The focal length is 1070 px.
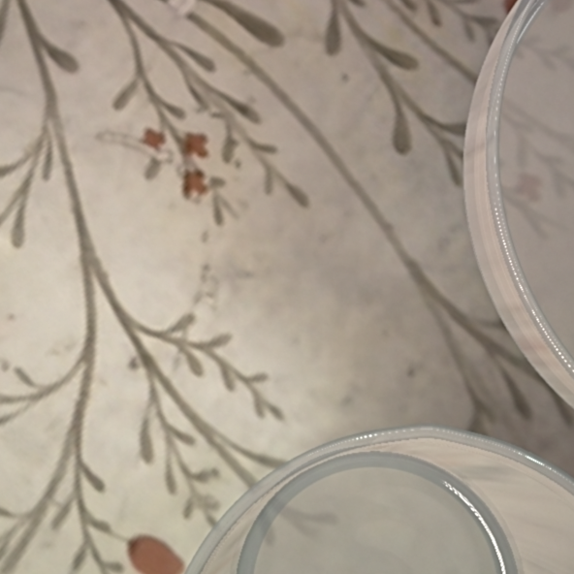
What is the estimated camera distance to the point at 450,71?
0.525 feet

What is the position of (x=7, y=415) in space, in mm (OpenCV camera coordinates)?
(-41, 19, 156)

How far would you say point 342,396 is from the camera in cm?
15.7

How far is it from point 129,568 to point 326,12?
87mm

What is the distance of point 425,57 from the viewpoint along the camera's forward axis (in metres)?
0.160

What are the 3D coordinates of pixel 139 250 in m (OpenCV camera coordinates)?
(-0.022, -0.005, 0.158)

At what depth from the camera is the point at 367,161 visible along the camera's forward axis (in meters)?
0.159

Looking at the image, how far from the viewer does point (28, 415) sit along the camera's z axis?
0.156 meters

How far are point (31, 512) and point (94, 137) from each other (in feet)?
0.183

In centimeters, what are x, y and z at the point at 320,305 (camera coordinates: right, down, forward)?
(0.5, 0.3, 15.8)

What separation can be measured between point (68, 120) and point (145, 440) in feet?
0.161

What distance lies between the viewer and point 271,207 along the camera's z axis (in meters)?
0.158

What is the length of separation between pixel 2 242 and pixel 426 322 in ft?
0.210

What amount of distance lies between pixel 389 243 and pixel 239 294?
2.3 centimetres

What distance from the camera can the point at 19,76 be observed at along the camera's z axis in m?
0.159

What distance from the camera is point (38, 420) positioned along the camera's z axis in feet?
0.512

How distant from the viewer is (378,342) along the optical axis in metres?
0.158

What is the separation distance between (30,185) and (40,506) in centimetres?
4.7
